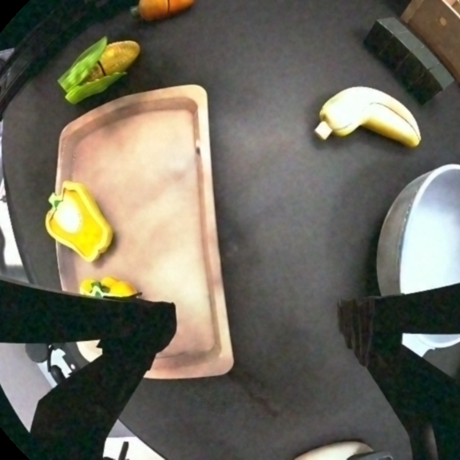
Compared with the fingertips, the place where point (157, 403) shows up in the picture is lower.
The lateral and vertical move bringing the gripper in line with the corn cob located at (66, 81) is 156mm left and 156mm up.
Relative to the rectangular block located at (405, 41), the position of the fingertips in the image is lower.
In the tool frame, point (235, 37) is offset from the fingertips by 18mm left, 210mm up and 73mm forward.
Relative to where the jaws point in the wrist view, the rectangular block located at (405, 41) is 203mm up.
